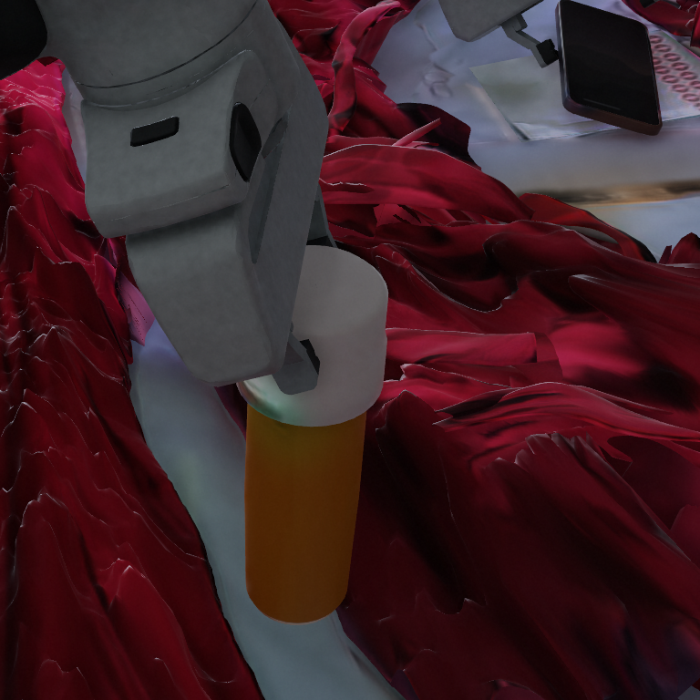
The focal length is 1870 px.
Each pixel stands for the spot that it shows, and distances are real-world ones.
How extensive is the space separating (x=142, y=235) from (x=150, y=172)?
3.1cm

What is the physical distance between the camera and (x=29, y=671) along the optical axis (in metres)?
0.92

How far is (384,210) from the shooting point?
119.1cm

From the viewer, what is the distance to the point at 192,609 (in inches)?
40.02

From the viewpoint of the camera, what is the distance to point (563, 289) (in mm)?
1148

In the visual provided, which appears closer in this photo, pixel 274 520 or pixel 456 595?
pixel 274 520

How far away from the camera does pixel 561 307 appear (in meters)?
1.15

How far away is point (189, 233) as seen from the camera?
29.34 inches

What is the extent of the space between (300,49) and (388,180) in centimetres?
24.8

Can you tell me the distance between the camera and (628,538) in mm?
984

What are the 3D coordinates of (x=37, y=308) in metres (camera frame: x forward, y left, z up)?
(1.150, 0.192, 0.025)

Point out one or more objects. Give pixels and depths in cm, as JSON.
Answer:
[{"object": "phone", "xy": [591, 44], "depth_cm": 148.5}, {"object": "orange bottle", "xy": [285, 543], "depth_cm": 93.2}]

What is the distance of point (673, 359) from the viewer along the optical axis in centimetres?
110.3

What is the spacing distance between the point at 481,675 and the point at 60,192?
48.8cm

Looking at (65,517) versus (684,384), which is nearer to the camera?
(65,517)

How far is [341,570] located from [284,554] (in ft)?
0.12

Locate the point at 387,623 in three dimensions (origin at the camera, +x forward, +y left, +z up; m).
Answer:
(1.015, -0.021, -0.149)
